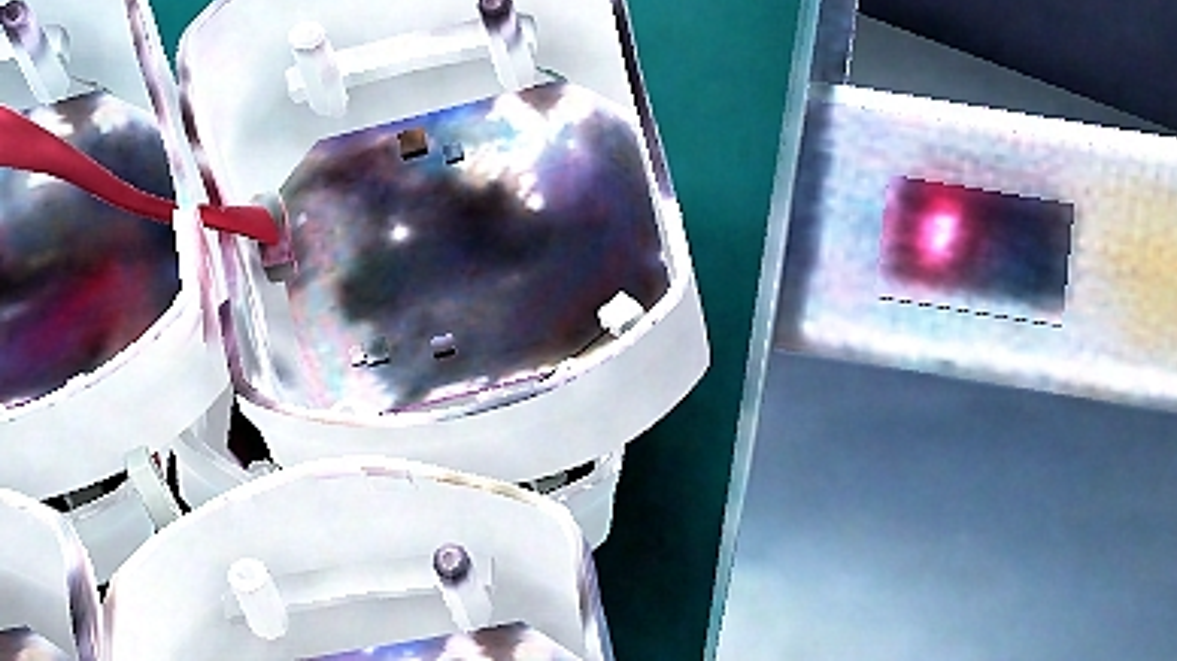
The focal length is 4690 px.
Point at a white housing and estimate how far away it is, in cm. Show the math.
Location: (489, 238)
Edge pixels: (218, 246), (664, 157)
Size in the image = √((664 - 218)² + (246 - 157)²) = 455 px
Actual size ≈ 6.6 cm
Depth = focal length × actual size / size in the image = 4690 × 6.6 / 455 = 68.0 cm
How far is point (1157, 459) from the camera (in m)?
0.57
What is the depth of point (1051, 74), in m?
0.68
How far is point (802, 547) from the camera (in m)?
0.60
